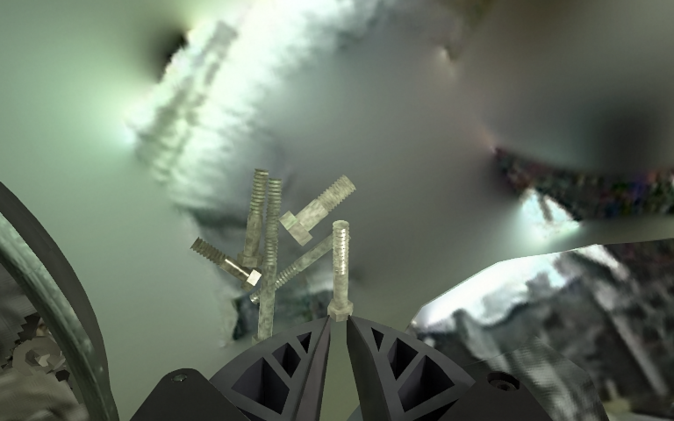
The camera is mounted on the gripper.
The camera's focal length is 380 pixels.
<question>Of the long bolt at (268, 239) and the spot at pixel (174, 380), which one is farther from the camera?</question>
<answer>the long bolt at (268, 239)</answer>
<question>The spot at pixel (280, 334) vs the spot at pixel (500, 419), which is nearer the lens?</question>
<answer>the spot at pixel (500, 419)</answer>
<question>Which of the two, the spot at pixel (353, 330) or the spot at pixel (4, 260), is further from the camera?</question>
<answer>the spot at pixel (353, 330)</answer>
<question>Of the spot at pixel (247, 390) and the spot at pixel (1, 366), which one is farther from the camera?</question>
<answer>the spot at pixel (1, 366)</answer>
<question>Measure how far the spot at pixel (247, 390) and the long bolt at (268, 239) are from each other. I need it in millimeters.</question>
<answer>63 mm</answer>
